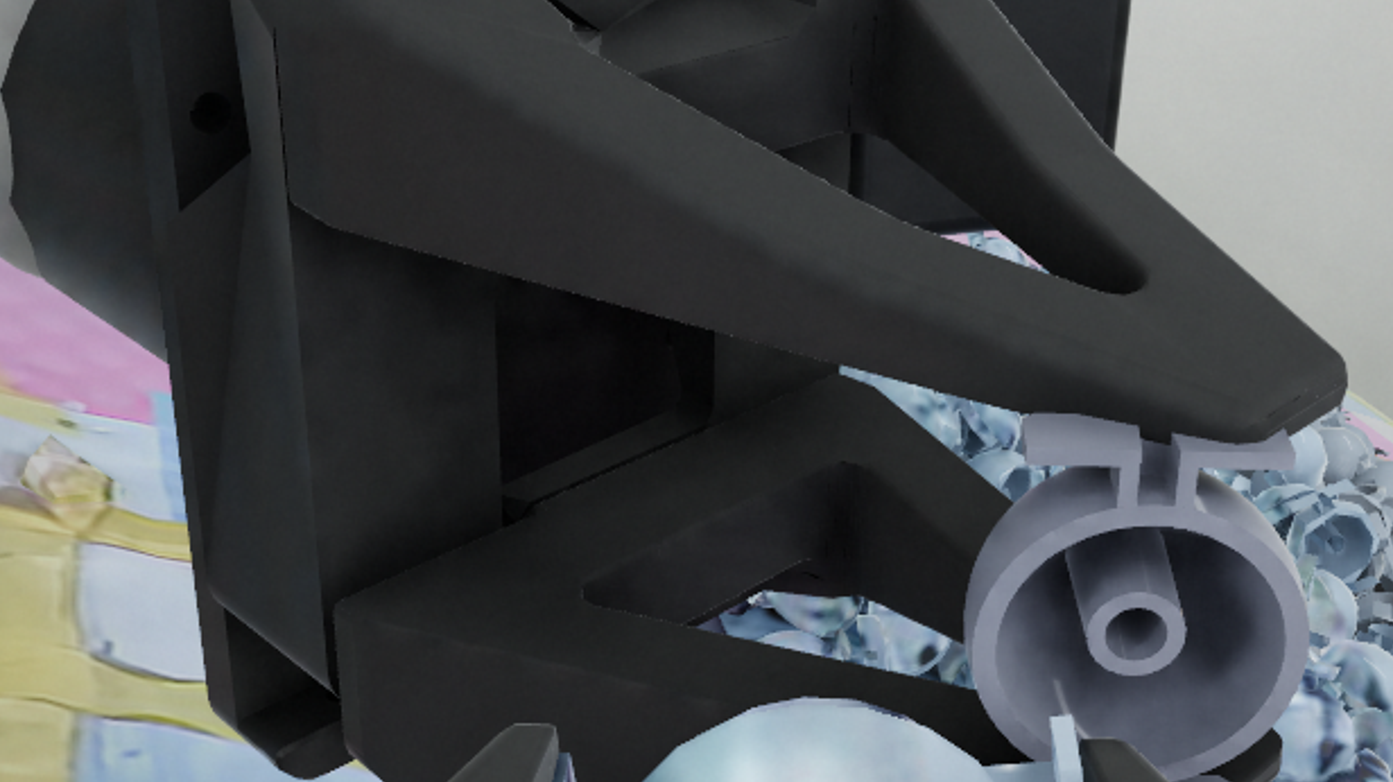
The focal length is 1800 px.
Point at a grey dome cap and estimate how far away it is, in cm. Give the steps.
Position in the image: (1106, 591)
Edge pixels: (983, 542), (1309, 649)
Span in the image = sqrt((1309 - 983)^2 + (649 - 542)^2) = 343 px
Real span: about 2.4 cm
Depth = focal length * real span / span in the image = 1800 * 2.4 / 343 = 12.6 cm
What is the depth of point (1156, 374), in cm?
12.3
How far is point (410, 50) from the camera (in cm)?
13.4
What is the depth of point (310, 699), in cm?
19.0
